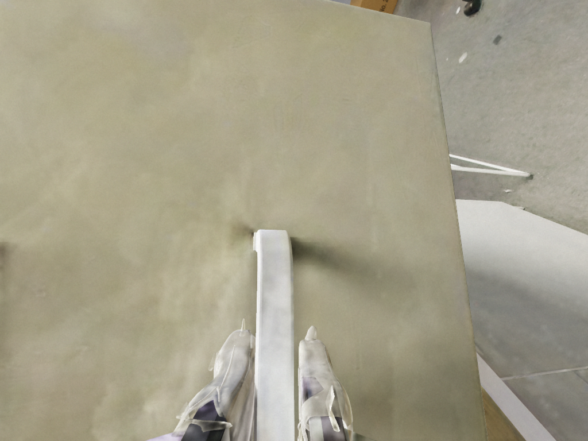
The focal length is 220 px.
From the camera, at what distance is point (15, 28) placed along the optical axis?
0.284 feet

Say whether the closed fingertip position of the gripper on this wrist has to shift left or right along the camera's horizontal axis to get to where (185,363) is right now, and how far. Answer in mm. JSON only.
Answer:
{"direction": "left", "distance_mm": 33}

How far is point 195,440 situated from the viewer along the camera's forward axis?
39 millimetres

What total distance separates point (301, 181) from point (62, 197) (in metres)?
0.088

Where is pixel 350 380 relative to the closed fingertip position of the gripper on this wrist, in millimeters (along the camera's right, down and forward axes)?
(27, 12, 14)

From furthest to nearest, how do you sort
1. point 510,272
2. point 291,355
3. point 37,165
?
point 510,272
point 37,165
point 291,355

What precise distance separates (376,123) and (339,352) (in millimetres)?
105

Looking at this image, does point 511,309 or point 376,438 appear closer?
point 376,438

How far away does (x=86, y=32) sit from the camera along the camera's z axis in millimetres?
92

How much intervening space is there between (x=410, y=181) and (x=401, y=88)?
0.168 feet

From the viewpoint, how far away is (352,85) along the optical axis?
0.367ft

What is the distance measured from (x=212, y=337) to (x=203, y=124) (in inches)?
3.31

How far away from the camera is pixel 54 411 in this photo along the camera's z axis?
68 millimetres

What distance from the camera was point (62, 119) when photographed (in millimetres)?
84

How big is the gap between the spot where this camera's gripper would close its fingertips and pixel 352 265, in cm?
4.8

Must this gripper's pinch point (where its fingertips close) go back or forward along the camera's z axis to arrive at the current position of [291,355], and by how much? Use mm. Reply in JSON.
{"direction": "back", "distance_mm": 18}

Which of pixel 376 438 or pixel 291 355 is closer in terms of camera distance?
pixel 291 355

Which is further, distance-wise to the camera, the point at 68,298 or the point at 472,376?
the point at 472,376

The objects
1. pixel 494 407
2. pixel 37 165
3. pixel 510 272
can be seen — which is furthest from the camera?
pixel 510 272

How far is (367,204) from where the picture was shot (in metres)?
0.102

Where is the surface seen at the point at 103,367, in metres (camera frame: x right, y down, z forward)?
(-0.062, 0.048, 0.073)

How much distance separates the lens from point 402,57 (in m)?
0.122

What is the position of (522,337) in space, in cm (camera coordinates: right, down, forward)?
(31.4, 16.1, 30.6)

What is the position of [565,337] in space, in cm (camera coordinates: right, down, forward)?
(38.3, 16.5, 31.5)

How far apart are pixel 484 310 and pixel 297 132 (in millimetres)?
421

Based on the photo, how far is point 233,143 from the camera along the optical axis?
0.095 metres

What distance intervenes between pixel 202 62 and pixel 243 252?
0.086 metres
